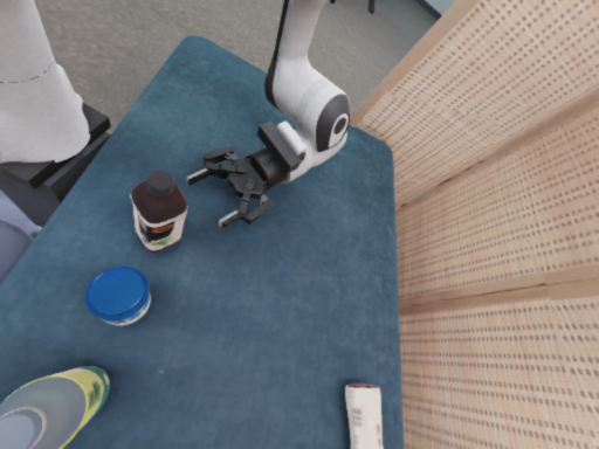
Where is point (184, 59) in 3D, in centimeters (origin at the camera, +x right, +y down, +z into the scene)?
(-28.7, -41.2, 64.5)

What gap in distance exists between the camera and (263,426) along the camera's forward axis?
0.42m

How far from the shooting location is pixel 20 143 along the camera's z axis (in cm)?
36.8

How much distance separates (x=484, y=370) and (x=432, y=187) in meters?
0.67

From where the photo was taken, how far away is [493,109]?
2.464 feet

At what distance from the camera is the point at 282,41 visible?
0.43 m

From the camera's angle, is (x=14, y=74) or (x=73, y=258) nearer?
(x=14, y=74)

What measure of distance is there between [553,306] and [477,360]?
224 millimetres

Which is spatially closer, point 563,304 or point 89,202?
point 89,202

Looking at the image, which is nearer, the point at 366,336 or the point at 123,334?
the point at 123,334

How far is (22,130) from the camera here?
1.166ft

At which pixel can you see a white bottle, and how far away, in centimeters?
(363, 426), 44.0 centimeters

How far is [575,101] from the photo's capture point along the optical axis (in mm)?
702

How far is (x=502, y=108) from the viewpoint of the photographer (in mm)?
744

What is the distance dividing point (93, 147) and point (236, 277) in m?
0.35

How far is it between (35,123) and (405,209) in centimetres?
118.9

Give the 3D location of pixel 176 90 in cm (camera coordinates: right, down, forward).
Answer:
(-28.5, -30.9, 59.7)

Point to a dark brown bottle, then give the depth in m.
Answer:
(169,214), 0.333 m

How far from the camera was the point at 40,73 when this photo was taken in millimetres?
319
